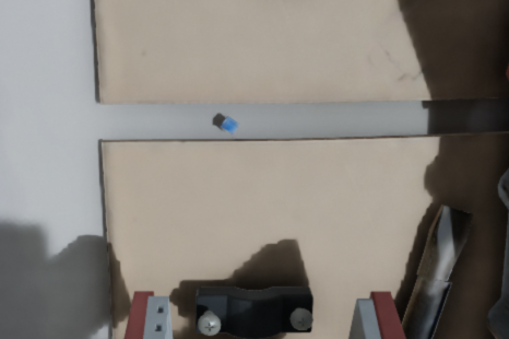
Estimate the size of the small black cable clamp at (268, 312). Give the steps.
Real size ≈ 2.7 cm
Opposite edges: (195, 312), (312, 312)
Size in pixels = 312 - 195 = 117 px
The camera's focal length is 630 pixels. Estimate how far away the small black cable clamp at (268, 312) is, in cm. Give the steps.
Distance from the camera = focal length · real size / size in pixels = 630 · 2.7 / 117 = 14.5 cm
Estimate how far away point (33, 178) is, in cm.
15.3
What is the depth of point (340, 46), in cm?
14.4
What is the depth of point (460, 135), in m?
0.149
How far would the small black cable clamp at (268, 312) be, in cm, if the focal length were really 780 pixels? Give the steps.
Distance from the camera = focal length · real size / size in pixels = 780 · 2.7 / 117 = 18.0 cm
